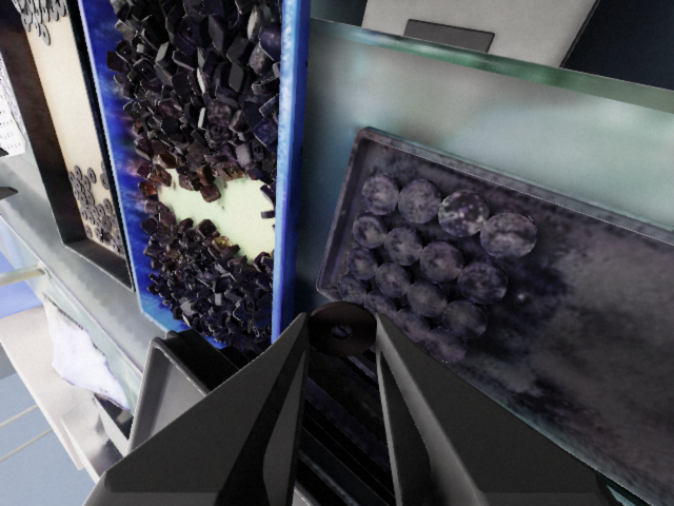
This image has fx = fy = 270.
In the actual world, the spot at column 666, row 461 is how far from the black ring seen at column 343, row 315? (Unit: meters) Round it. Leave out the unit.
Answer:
0.23
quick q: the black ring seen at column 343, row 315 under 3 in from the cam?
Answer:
nope
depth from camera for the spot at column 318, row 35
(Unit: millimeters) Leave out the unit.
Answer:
216
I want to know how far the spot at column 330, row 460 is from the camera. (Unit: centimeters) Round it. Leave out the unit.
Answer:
14
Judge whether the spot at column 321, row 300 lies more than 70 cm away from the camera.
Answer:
nope
